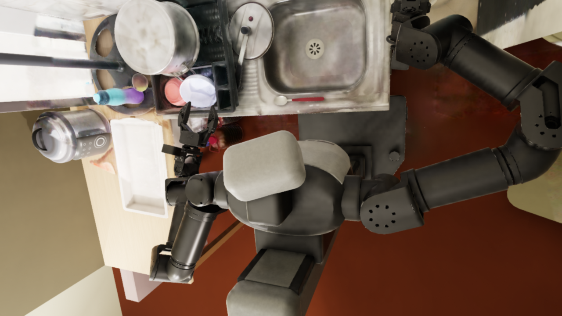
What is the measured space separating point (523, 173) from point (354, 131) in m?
1.137

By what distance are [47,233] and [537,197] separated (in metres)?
2.668

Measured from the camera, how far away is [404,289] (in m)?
2.061

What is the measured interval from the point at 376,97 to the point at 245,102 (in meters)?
0.526

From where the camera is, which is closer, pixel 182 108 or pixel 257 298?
pixel 257 298

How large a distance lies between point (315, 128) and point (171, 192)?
36.68 inches

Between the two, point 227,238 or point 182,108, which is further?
point 227,238

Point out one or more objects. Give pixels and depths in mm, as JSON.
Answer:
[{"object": "black round stand", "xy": [117, 74], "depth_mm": 1464}, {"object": "large metal pot", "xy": [176, 42], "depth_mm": 1057}, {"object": "red handled spoon", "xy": [284, 100], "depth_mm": 1184}, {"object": "pot lid", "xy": [253, 20], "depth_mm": 1137}, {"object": "white tray", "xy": [137, 195], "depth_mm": 1654}, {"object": "electric cooker", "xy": [84, 121], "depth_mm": 1473}]

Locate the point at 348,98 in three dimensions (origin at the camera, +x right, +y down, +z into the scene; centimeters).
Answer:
(24.9, -22.0, 109.6)

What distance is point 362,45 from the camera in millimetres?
1161

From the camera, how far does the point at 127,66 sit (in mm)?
1431

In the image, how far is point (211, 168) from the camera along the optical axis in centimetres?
240.6

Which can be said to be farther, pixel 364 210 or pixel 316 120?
pixel 316 120

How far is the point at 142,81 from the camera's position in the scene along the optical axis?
137.3 cm

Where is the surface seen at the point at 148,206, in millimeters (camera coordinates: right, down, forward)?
(-722, 266, 1623)

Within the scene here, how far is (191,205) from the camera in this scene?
2.642 ft

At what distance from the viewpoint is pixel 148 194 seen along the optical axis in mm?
1622

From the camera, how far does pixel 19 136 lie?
1.465 m
